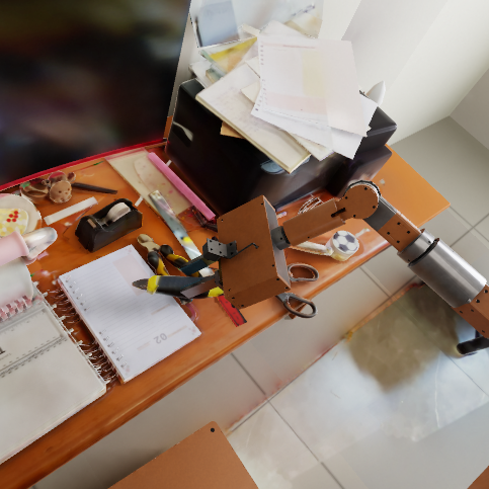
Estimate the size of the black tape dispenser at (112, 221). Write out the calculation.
Real size ≈ 12.0 cm
Edges: (78, 240), (136, 209)
Size in pixels = √((136 − 78)² + (240 − 209)²) = 66 px
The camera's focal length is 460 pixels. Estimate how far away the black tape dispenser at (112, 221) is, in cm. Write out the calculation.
Distance = focal length × real size ÷ size in pixels = 460 × 12.0 ÷ 66 = 83.6 cm
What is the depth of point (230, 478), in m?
1.196
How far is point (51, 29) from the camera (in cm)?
60.6
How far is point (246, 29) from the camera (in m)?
0.875
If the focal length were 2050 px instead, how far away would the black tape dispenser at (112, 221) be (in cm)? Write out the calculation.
Distance = focal length × real size ÷ size in pixels = 2050 × 12.0 ÷ 66 = 372.7 cm
